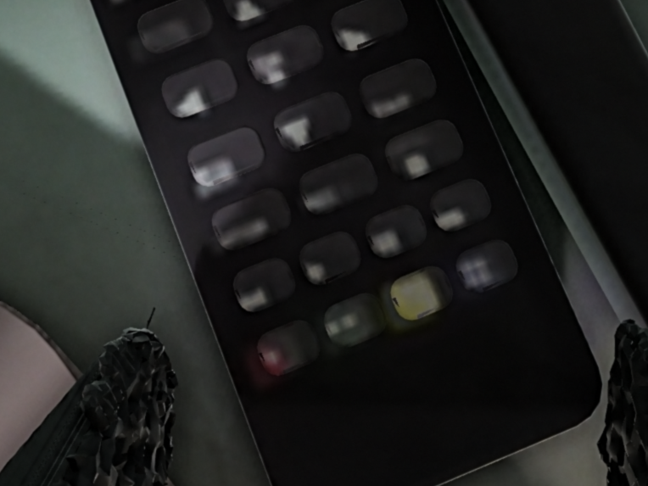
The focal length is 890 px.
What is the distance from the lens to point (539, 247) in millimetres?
118

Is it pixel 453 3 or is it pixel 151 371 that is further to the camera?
pixel 453 3

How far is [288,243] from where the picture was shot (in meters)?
0.120

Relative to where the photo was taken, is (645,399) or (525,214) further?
(525,214)

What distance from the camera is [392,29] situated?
123mm

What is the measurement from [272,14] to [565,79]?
0.137 ft

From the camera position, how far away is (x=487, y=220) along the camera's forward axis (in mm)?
119

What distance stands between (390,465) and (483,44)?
0.059 meters

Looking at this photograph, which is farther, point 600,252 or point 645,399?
point 600,252

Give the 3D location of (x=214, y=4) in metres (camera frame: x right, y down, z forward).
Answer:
(-0.016, -0.034, 0.125)

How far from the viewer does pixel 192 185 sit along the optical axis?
12.2 centimetres

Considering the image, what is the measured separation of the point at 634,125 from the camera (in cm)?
11.6

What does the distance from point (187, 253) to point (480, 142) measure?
0.140 ft

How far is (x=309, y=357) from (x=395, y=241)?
0.019 meters

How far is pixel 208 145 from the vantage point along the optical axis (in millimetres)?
122

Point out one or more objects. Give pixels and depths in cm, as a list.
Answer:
- black remote (430, 303): 11.8 cm

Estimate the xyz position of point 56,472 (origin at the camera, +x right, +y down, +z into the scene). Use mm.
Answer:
(-24, 21, 84)

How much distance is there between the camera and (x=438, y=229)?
0.119 metres
